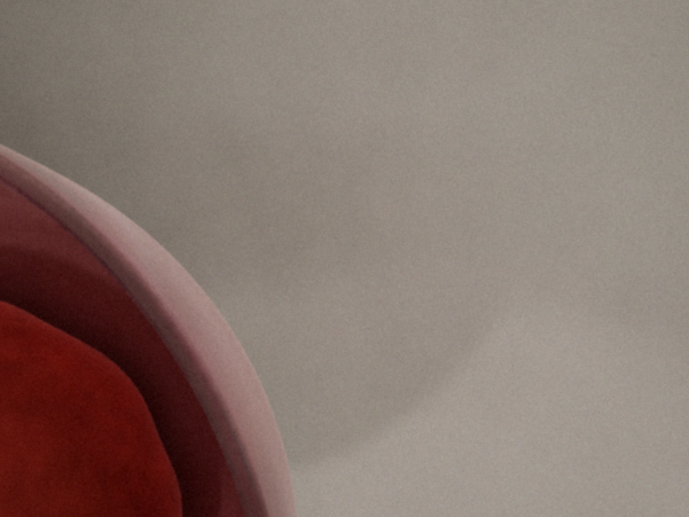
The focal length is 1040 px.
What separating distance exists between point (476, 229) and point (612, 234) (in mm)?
35

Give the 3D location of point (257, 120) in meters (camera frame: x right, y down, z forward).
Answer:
(-0.024, -0.038, 0.285)

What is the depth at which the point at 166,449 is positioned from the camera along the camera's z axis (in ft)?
0.664

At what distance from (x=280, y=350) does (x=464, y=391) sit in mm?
52

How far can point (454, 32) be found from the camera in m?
0.272

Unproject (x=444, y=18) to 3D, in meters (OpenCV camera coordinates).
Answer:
(0.026, -0.062, 0.272)

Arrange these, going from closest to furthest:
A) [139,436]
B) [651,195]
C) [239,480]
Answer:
[239,480]
[139,436]
[651,195]

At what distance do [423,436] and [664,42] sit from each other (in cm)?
12.0

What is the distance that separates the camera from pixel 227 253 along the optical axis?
0.953ft

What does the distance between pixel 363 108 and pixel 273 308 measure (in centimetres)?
6.1

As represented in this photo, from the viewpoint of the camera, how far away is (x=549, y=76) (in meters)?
0.268

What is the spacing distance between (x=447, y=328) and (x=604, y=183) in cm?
5.6

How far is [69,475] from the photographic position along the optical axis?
16.1 centimetres

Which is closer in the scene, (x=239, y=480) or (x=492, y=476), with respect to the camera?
(x=239, y=480)

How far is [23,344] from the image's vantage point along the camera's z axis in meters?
0.174

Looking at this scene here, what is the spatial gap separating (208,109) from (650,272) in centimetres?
12.6

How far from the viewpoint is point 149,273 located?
0.440 ft

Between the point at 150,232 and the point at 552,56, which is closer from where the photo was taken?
the point at 552,56

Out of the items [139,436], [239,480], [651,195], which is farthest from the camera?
[651,195]

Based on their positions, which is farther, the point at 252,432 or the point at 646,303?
the point at 646,303

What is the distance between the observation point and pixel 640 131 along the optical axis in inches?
10.42

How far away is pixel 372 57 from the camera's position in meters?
0.277

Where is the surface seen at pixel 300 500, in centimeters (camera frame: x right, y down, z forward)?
(-1.2, 6.8, 29.3)
